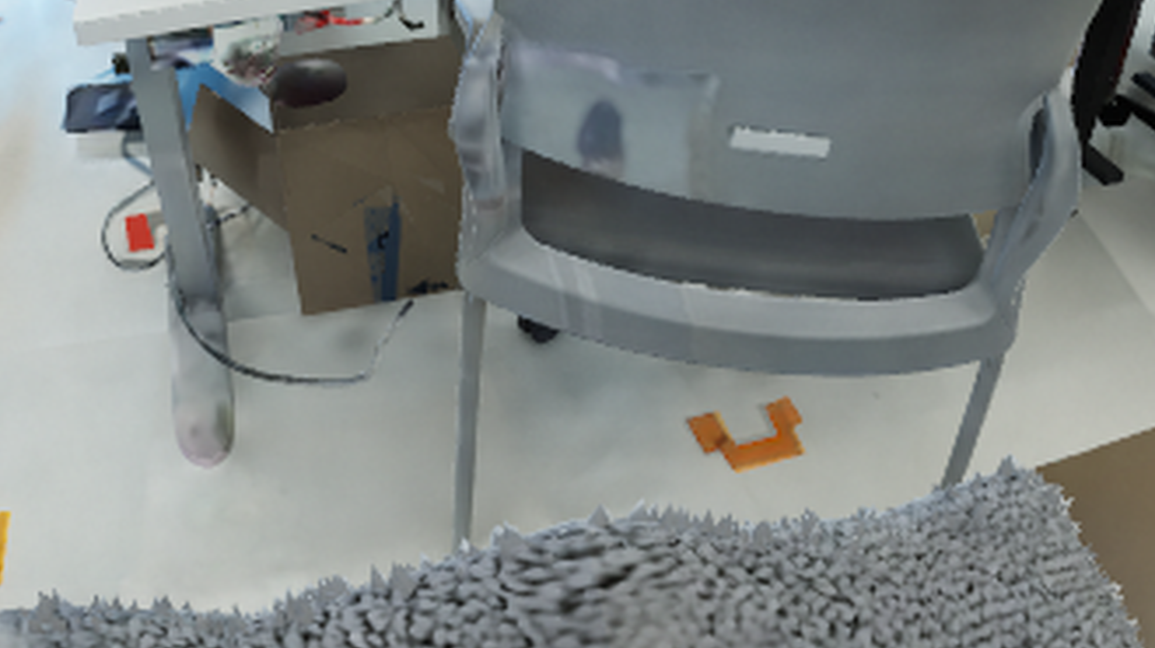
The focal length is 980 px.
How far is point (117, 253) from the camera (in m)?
1.541
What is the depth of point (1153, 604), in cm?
14.7
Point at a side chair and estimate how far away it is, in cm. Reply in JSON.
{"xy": [820, 131], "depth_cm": 70.2}
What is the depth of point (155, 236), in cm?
158.6
